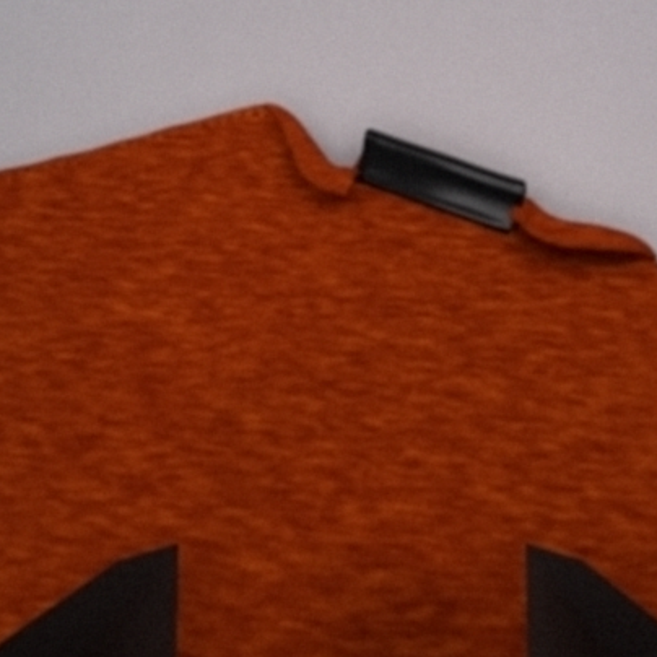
**How far left or right of the fingertips is the surface at column 526, row 303 (m)?**
0.045 to the right

**if the hand moves 0.02 m straight ahead, does it still fall short of the surface at column 526, row 303
Reply YES or NO.**
YES

**Do we move right or left to line up with the surface at column 106, row 44?**
left

**Looking at the wrist feed, should the fingers be moved up or down to point at the surface at column 360, row 34?**
up

**Estimate the distance from the camera to the surface at column 106, row 44. In m, please. Number only.**
0.164

**Report the distance the surface at column 360, row 34 lies ahead of the fingertips along the gripper's heading. In m, please. Number only.**
0.081

**Which way in the onboard image, up or down, gets the tool pointing at the surface at column 526, row 303?**
up

